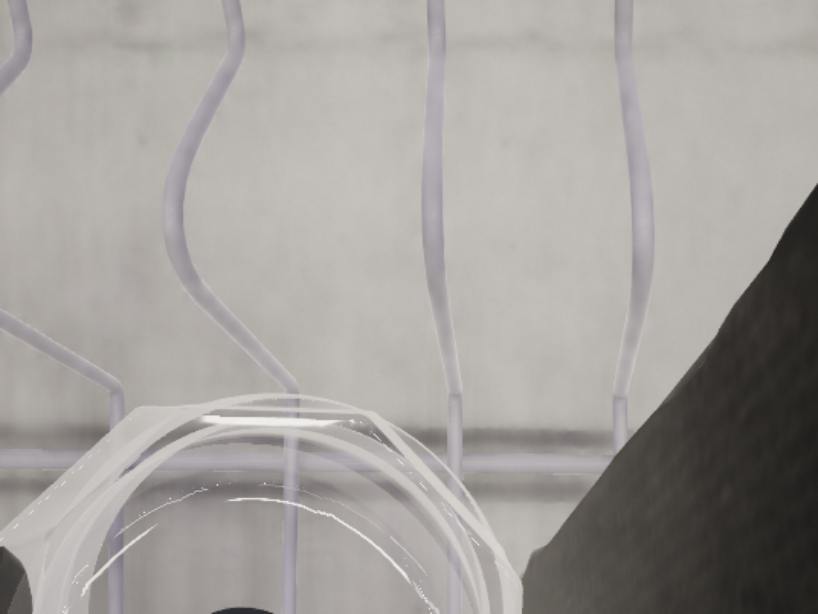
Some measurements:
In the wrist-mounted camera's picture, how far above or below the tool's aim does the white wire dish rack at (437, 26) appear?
The vertical component of the white wire dish rack at (437, 26)'s offset from the gripper axis, in the wrist image, is 0.048 m up.
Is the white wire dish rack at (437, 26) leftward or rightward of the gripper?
With the gripper as reference, the white wire dish rack at (437, 26) sits to the right.
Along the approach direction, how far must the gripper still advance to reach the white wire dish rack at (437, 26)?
Along where the gripper points, the separation between its tips and the white wire dish rack at (437, 26) is 0.073 m.
